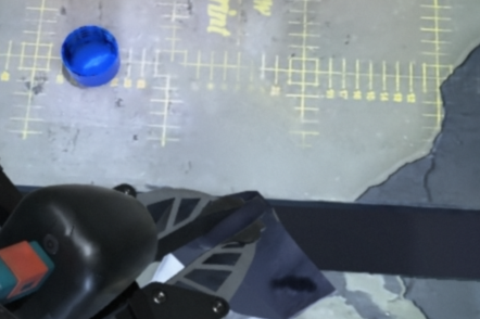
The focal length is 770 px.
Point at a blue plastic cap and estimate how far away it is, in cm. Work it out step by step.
Position in the image: (93, 66)
Opposite edges: (77, 28), (105, 83)
Span in the image = sqrt((105 - 77)^2 + (83 - 28)^2) = 62 px
Actual span: about 4.4 cm
Distance = focal length * actual span / span in the image = 770 * 4.4 / 62 = 54.6 cm
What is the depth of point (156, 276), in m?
0.526
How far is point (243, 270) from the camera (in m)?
0.303
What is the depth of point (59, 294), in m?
0.189
